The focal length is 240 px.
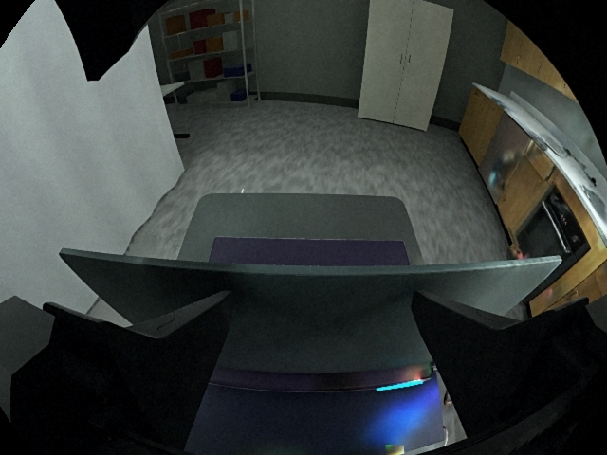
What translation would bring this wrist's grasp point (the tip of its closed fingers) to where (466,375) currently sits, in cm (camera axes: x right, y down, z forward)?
(4.7, 1.7, -4.7)

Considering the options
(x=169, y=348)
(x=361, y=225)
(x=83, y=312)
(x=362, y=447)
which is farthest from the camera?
(x=83, y=312)

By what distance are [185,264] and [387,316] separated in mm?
112

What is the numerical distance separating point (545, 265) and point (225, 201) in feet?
2.23

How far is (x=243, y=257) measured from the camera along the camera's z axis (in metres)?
0.38

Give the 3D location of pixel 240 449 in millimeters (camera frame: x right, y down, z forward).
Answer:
(-85, 301, 223)

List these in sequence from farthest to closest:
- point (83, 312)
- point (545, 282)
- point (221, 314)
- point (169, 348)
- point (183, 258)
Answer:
point (83, 312)
point (545, 282)
point (183, 258)
point (221, 314)
point (169, 348)

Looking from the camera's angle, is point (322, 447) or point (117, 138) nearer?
point (322, 447)

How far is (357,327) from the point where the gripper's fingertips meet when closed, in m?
0.05

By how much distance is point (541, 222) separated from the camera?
1146 millimetres

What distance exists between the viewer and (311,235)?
585 millimetres

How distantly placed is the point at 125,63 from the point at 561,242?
3.11m

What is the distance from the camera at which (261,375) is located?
265 millimetres

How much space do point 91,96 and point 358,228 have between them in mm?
1681

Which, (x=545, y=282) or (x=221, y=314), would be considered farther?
(x=545, y=282)

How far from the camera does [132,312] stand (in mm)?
147

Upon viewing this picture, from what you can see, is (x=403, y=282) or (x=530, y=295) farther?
(x=530, y=295)

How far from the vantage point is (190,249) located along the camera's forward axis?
1.798 feet

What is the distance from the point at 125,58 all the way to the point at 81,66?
1.288 feet

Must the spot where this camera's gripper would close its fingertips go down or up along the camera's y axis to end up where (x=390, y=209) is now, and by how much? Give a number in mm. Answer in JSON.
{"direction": "up", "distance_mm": 85}

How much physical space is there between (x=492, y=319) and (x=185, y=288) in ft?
0.43

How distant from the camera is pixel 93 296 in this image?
121.5cm

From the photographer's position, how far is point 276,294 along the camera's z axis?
4.30 inches

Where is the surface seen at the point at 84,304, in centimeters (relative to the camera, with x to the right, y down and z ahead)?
(-152.9, 54.1, 114.7)

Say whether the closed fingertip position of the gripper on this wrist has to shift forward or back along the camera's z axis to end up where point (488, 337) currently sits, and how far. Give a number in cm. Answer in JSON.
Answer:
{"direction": "back", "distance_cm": 5.3}

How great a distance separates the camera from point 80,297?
1.10 metres

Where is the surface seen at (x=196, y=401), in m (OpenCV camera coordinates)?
(-0.038, 0.061, 0.064)
